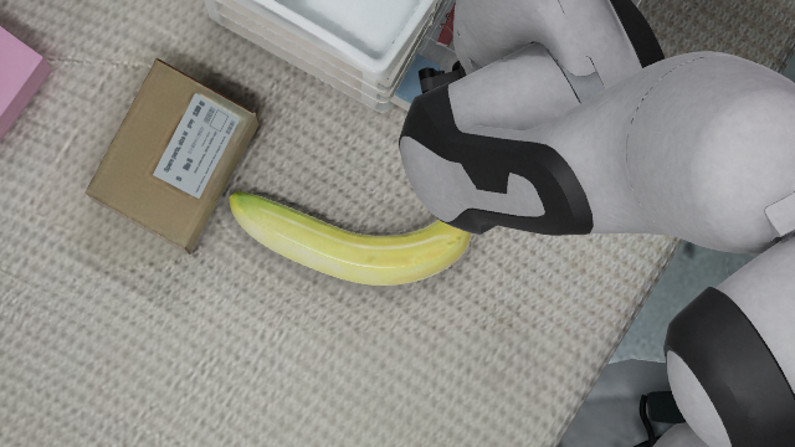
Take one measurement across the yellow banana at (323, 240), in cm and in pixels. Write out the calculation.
Physical span ≈ 16.5 cm
Opposite edges: (242, 228), (456, 260)
Span in the image = √((456 - 242)² + (260 - 228)²) = 216 px
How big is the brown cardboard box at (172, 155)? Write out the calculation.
Physical span ≈ 11.7 cm
Opposite edges: (136, 225), (209, 87)
Span in the image = √((209 - 136)² + (225 - 87)²) = 156 px
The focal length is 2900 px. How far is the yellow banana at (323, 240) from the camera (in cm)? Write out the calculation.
Distance from the camera = focal length · physical span / span in the image = 2900 · 16.5 / 216 = 221.5 cm
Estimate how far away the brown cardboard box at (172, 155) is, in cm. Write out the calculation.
Distance from the camera = focal length · physical span / span in the image = 2900 · 11.7 / 156 = 217.5 cm
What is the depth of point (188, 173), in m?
2.165
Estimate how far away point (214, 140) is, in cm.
216.8
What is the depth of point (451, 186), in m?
1.861
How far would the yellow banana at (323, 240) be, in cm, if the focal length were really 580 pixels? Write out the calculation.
Distance from the camera = focal length · physical span / span in the image = 580 · 16.5 / 216 = 44.3 cm
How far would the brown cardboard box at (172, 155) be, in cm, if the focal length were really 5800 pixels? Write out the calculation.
Distance from the camera = focal length · physical span / span in the image = 5800 · 11.7 / 156 = 435.0 cm
